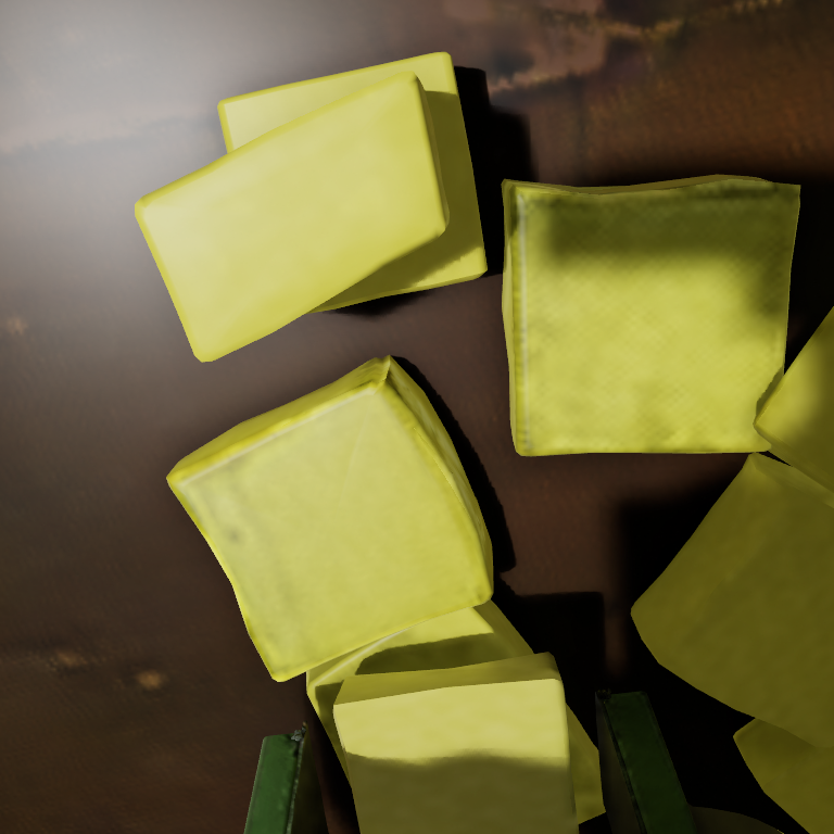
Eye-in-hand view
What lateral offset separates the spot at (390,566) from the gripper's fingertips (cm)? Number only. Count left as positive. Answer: 1.1
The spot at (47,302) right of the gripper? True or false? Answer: false
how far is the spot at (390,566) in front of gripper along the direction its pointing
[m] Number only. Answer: 0.014
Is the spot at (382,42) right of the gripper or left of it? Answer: left
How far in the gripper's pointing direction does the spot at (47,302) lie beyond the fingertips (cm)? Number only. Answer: 3.4
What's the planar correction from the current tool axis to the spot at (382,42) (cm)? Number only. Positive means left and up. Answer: 1.2, 11.3
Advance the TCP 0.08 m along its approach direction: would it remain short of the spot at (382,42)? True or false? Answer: false
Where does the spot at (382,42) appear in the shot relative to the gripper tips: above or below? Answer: above
